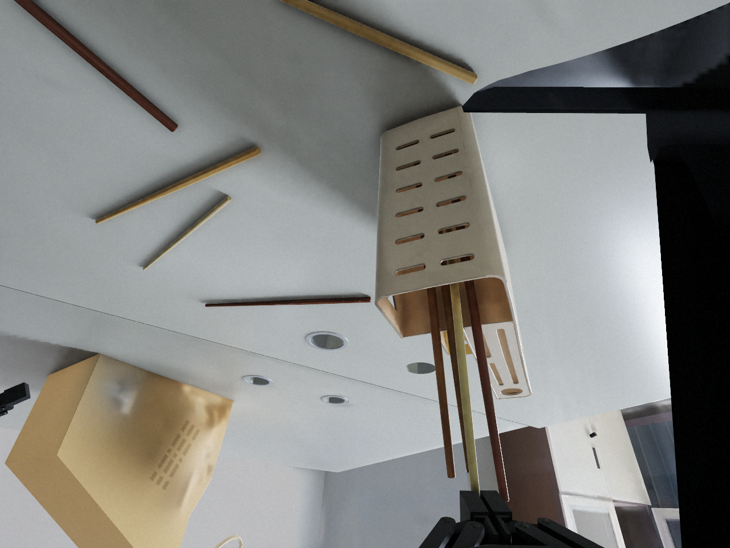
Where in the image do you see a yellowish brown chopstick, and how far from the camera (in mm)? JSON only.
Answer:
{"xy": [380, 37], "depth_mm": 256}

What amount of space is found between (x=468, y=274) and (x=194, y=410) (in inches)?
34.21

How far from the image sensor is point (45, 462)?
27.00 inches

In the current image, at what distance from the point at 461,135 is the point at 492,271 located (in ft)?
0.396

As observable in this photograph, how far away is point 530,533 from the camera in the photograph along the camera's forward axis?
0.143 m

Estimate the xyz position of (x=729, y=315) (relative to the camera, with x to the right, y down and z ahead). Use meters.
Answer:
(0.014, 0.002, 0.014)

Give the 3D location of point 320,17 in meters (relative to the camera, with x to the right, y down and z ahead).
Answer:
(-0.029, -0.166, 0.249)

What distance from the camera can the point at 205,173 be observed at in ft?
1.179

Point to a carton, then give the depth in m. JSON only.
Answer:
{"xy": [146, 479], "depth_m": 0.754}

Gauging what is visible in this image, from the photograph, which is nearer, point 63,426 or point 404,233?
point 404,233

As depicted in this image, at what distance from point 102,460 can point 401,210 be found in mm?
781

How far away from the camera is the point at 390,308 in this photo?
0.250 meters

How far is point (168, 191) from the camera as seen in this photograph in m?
0.381

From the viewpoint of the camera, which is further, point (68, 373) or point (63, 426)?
point (68, 373)

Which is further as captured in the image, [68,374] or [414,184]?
[68,374]

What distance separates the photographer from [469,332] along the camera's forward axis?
0.254 meters

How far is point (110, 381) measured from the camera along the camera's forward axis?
75.7cm

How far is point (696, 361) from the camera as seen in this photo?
0.014 m

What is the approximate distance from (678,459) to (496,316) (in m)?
0.241
